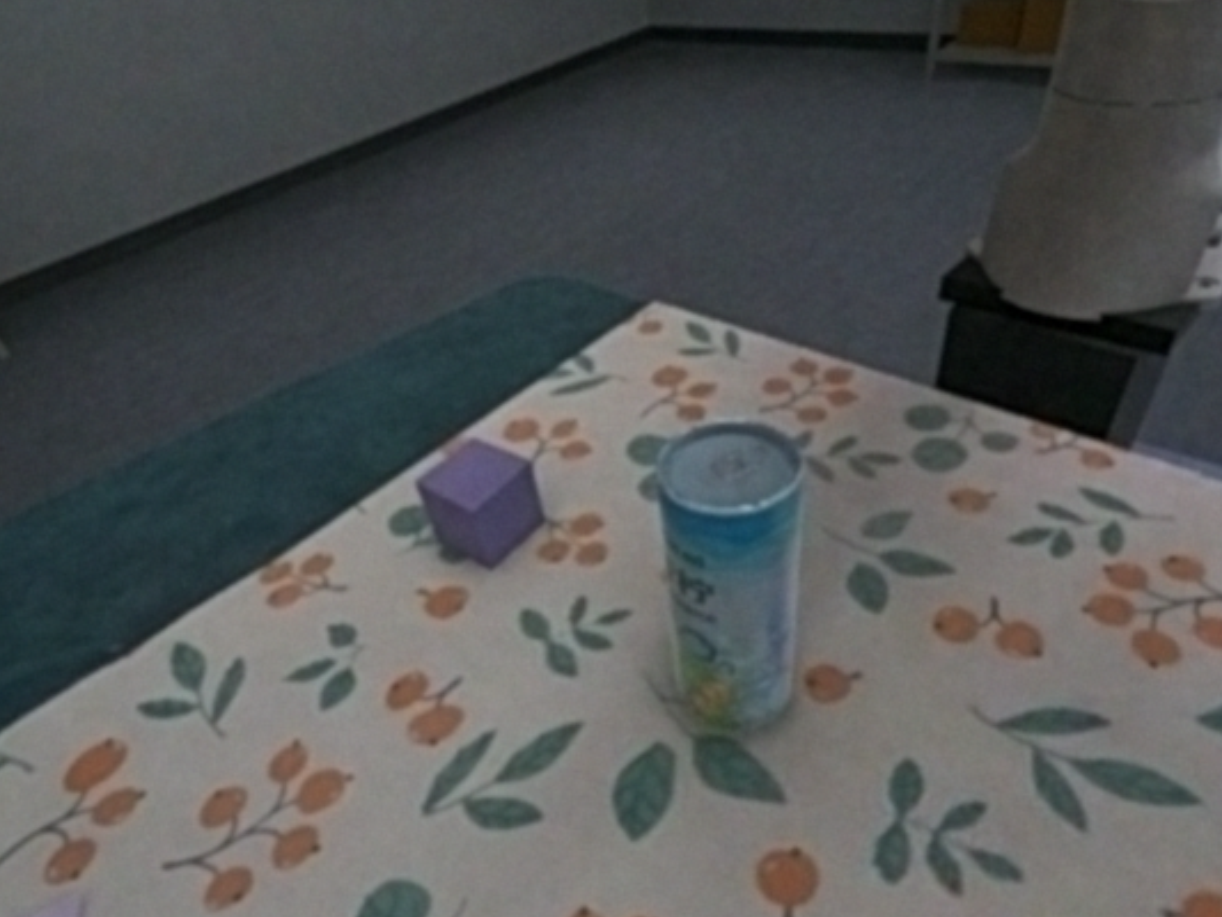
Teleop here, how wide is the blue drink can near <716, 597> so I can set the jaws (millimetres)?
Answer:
53 millimetres
